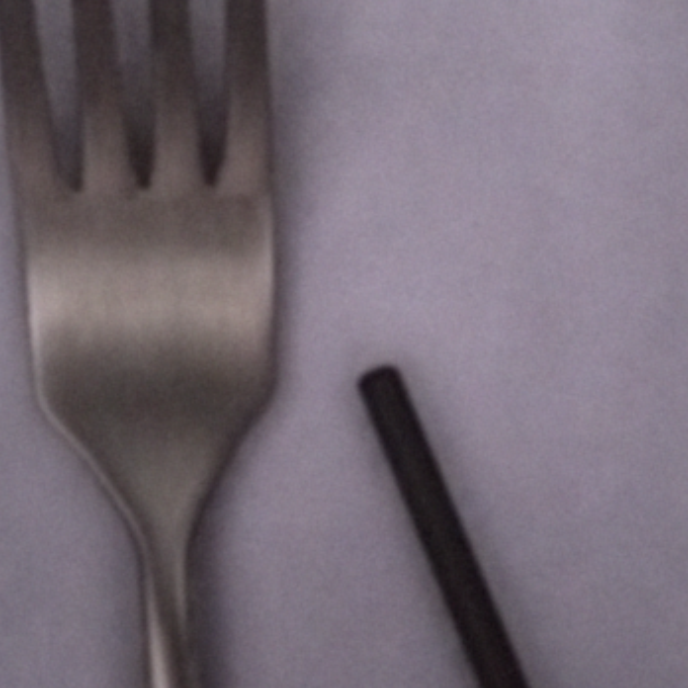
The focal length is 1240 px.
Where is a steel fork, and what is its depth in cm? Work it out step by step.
Location: (117, 374)
Edge pixels: (45, 418), (272, 400)
Size in the image = √((272 - 45)² + (418 - 400)²) = 228 px
Actual size ≈ 2.1 cm
Distance = focal length · actual size / size in the image = 1240 · 2.1 / 228 = 11.4 cm
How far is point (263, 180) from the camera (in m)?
0.110
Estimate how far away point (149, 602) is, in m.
0.115
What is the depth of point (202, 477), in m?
0.116
